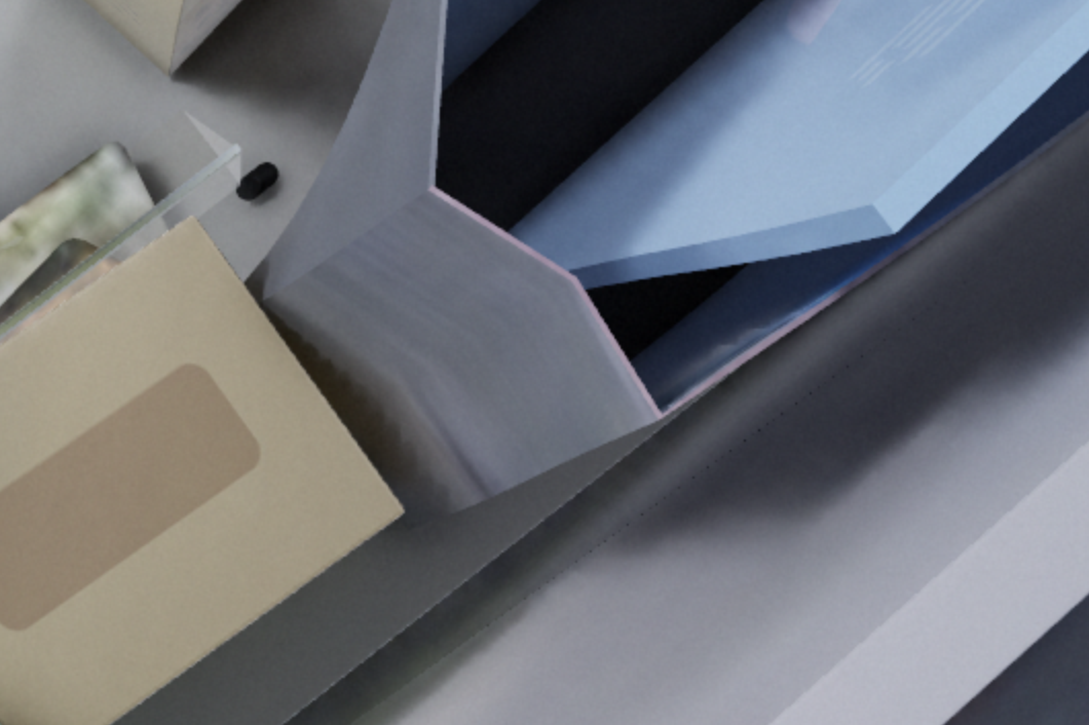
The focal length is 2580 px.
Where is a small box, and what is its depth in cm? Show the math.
Position in the image: (101, 510)
Edges: (4, 341), (220, 644)
Size in the image = sqrt((220 - 4)^2 + (644 - 341)^2) = 372 px
Physical size ≈ 7.7 cm
Depth = focal length * physical size / size in the image = 2580 * 7.7 / 372 = 53.4 cm
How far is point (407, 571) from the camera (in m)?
0.642
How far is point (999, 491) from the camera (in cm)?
36.8
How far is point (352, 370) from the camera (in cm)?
55.8
